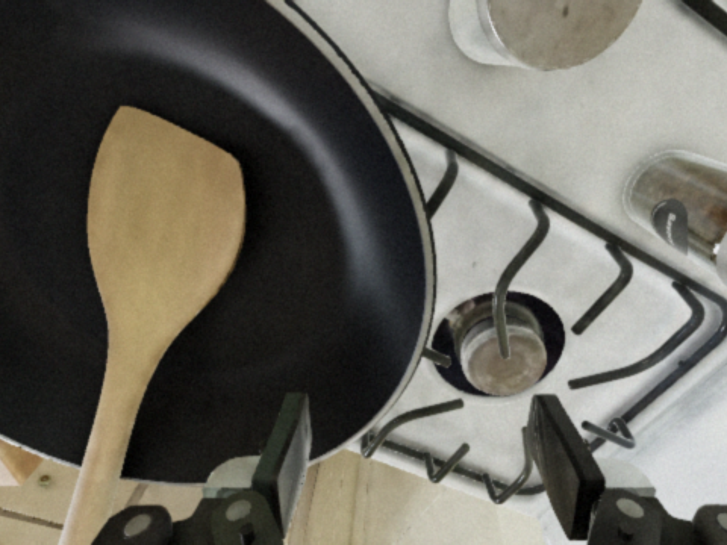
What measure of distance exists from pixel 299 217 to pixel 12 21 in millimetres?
128

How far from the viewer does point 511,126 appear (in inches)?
8.15

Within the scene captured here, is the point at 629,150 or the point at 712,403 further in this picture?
the point at 712,403

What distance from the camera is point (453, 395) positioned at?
0.33 meters

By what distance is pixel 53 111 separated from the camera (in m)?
0.19

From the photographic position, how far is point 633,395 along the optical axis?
0.982 feet

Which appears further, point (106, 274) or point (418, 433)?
point (418, 433)

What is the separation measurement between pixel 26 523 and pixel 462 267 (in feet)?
4.74

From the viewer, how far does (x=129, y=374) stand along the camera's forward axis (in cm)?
21.2

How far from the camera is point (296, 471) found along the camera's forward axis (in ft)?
0.38

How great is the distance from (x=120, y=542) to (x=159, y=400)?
0.19 meters

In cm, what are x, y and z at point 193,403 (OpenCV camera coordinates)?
(-10.5, 8.2, 26.1)

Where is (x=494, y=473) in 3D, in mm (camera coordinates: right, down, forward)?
(118, 178, 352)

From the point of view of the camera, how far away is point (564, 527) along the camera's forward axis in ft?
0.35

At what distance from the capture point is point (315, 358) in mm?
241

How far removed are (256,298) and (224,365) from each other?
5.6 cm

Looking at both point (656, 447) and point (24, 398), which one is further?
point (656, 447)

